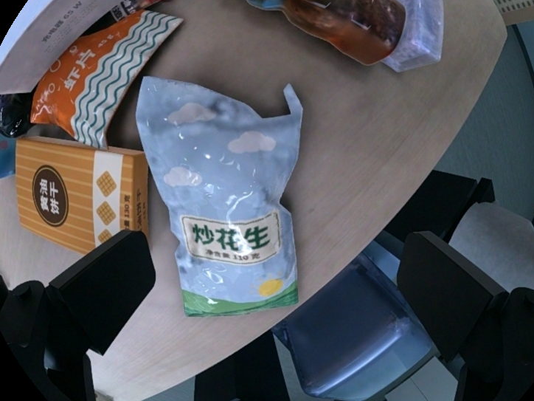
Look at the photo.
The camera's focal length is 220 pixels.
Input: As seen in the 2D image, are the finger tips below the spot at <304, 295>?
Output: no
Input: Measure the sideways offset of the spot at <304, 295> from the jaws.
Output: 2.5 centimeters right
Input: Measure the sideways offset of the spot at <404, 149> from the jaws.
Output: 12.0 centimeters right
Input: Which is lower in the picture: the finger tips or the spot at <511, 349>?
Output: the spot at <511, 349>
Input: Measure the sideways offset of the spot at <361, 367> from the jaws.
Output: 11.3 centimeters right
